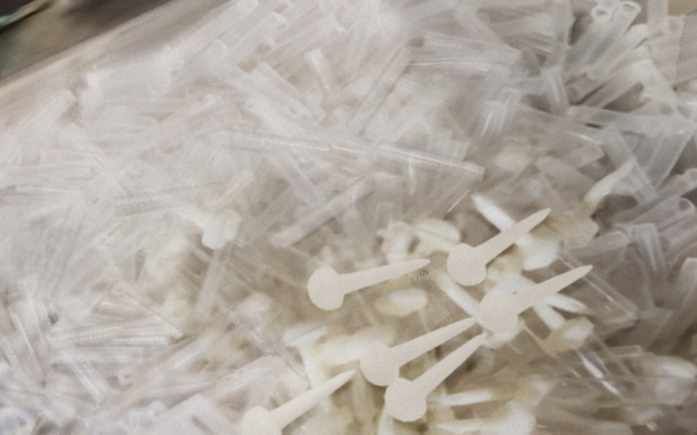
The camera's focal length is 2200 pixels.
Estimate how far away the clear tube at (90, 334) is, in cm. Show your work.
Physical size ≈ 4.1 cm
Edges: (50, 342), (162, 321)
Apparent size = √((162 − 50)² + (342 − 321)²) = 114 px
Depth = focal length × physical size ÷ apparent size = 2200 × 4.1 ÷ 114 = 79.1 cm
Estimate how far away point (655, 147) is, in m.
0.85
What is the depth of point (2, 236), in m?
0.83
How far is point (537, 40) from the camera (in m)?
0.88
